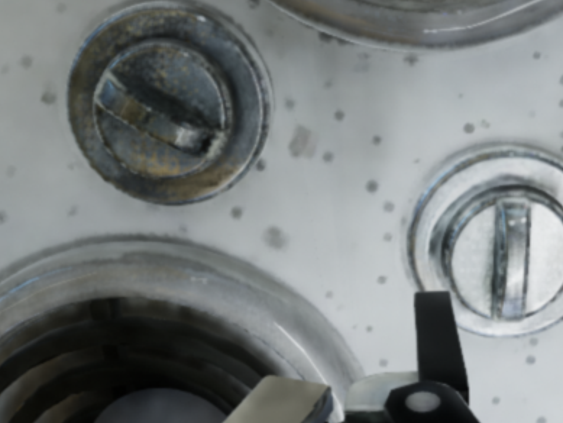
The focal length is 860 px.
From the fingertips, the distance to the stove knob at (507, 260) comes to 4cm.
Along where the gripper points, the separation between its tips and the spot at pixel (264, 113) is 6cm.
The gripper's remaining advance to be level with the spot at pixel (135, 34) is 6cm.
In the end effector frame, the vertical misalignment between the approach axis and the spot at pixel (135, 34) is 5cm up.
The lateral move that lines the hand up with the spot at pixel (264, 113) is 6cm to the left.
